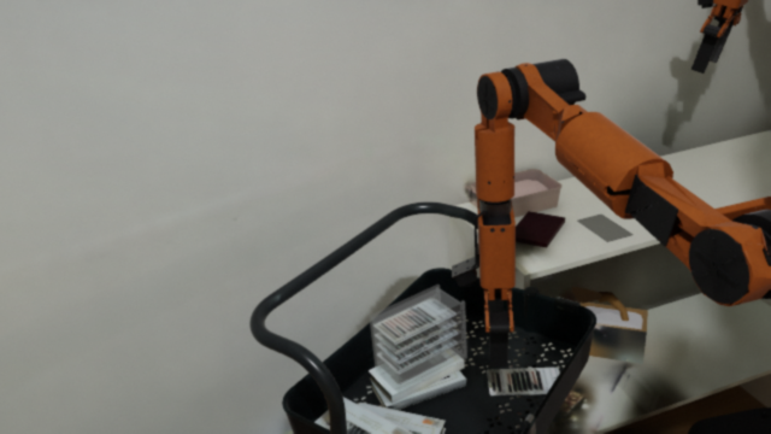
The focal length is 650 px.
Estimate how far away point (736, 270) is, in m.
0.456
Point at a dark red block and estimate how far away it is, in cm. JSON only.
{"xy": [535, 233], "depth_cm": 116.7}
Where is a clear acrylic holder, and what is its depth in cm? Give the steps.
Position in the image: (427, 347)
Opposite edges: (374, 359), (466, 317)
Size in pixels = √((466 - 374)² + (359 - 317)²) = 101 px
Real size ≈ 13.3 cm
Distance = focal length × real size / size in pixels = 650 × 13.3 / 101 = 85.6 cm
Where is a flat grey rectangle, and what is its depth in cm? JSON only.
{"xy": [608, 226], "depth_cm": 118.2}
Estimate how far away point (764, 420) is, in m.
1.128
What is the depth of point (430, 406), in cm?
85.8
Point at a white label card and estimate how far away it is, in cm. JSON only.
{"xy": [523, 379], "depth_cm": 88.6}
